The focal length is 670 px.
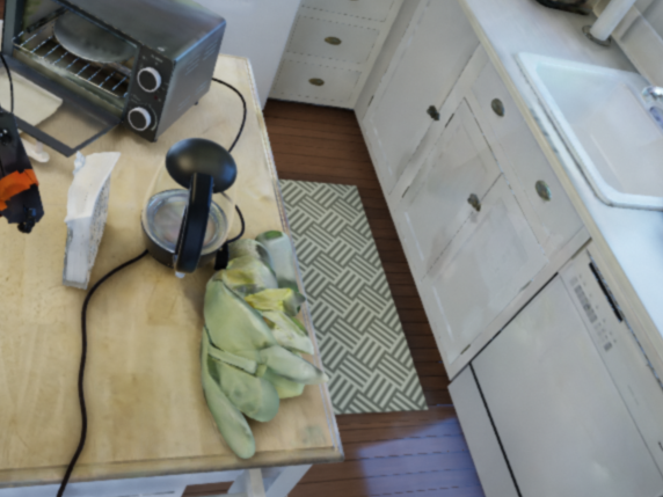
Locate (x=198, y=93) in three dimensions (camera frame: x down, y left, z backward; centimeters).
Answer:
(-33.1, 28.4, -141.8)

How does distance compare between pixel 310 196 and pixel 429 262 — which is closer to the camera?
pixel 429 262

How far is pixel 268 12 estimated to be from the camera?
250.7 cm

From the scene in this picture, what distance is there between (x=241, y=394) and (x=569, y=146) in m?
1.281

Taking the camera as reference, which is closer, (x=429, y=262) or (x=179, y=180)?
(x=179, y=180)

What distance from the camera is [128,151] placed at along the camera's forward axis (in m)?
1.310

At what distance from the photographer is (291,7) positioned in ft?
8.253

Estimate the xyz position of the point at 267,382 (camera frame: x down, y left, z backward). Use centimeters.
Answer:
(20.8, 10.0, -101.9)

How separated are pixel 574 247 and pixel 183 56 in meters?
1.151

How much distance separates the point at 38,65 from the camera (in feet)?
4.307

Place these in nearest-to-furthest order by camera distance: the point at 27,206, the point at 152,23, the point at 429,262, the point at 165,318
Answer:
the point at 27,206
the point at 165,318
the point at 152,23
the point at 429,262

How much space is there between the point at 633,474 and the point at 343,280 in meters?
1.213

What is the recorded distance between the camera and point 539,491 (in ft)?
6.178

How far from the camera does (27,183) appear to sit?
28.79 inches

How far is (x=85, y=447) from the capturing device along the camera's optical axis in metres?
0.918

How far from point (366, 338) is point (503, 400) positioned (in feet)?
1.780

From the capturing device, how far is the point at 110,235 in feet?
3.824
